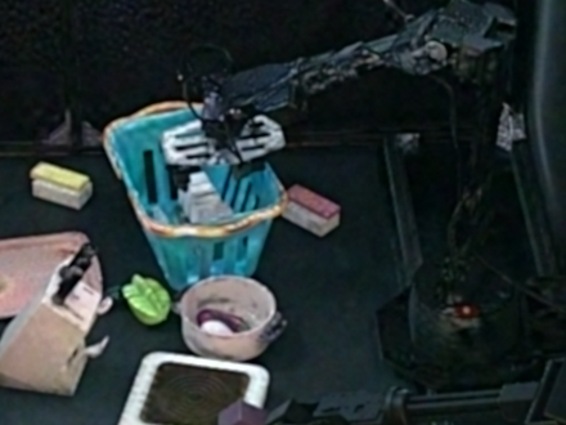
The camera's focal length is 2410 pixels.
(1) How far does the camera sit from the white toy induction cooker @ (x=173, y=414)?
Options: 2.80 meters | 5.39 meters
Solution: 2.80 meters
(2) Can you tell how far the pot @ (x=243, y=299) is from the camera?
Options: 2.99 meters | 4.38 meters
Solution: 2.99 meters
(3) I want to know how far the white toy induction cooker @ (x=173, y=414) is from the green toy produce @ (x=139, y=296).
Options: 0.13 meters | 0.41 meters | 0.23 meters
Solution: 0.23 meters
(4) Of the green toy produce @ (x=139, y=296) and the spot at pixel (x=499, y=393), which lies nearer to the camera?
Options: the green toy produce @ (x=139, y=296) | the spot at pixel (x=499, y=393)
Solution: the spot at pixel (x=499, y=393)
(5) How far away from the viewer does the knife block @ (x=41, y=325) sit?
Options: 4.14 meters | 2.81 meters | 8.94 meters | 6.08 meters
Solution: 2.81 meters
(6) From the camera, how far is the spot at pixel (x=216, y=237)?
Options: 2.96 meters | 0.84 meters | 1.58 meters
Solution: 2.96 meters
